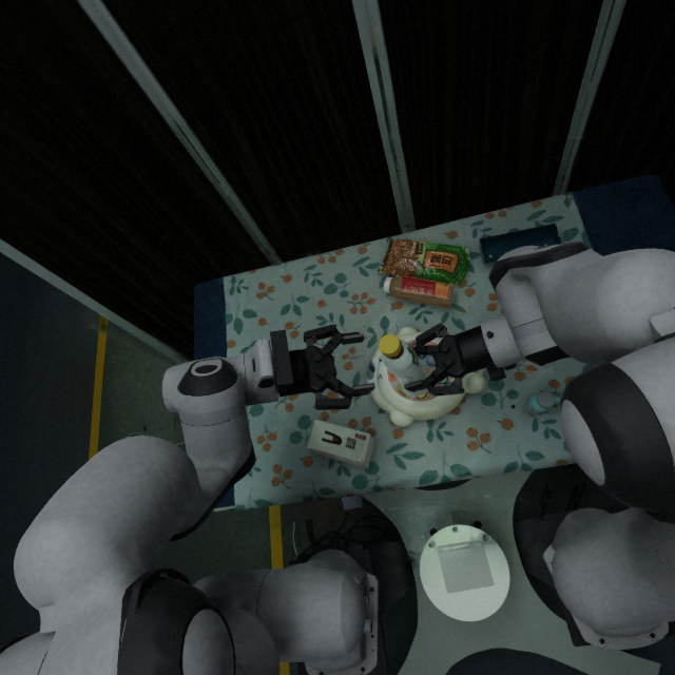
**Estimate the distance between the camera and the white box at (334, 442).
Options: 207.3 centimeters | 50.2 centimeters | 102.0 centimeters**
102.0 centimeters

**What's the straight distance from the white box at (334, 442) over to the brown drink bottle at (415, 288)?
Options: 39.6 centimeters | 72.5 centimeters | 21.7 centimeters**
39.6 centimeters

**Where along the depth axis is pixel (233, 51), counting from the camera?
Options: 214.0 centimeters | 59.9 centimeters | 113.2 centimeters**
113.2 centimeters

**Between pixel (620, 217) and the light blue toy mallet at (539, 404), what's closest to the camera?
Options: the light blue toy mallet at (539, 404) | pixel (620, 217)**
the light blue toy mallet at (539, 404)

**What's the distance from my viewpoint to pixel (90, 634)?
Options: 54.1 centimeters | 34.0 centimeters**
34.0 centimeters

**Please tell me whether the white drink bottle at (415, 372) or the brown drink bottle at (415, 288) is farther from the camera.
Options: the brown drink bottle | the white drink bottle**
the brown drink bottle

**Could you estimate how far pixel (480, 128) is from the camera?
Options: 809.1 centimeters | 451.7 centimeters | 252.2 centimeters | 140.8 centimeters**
140.8 centimeters

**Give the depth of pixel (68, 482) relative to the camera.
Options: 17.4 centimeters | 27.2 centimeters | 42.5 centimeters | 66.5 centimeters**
42.5 centimeters

